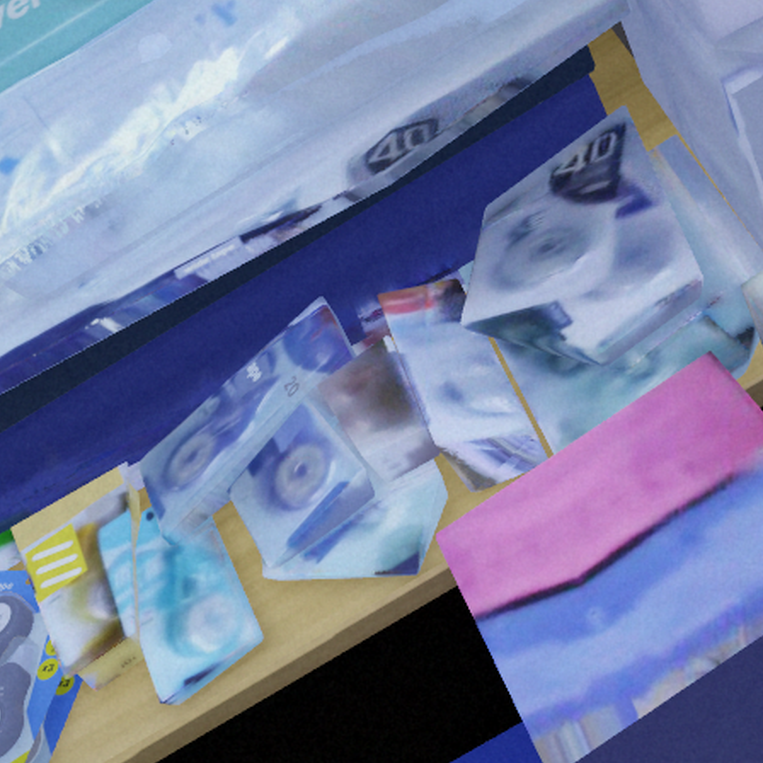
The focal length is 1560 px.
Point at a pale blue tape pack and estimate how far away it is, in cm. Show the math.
Pixel: (567, 292)
Endpoints: (482, 334), (667, 196)
Size in the image = √((667 − 482)² + (334 − 196)²) = 231 px
Real size ≈ 14.5 cm
Depth = focal length × real size ÷ size in the image = 1560 × 14.5 ÷ 231 = 97.9 cm
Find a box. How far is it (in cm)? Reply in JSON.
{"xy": [603, 602], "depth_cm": 81.5}
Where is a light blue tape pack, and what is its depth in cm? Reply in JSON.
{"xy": [290, 515], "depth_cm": 96.5}
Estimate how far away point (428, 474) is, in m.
0.958
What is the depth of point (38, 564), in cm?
105.1
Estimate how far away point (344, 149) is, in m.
0.996
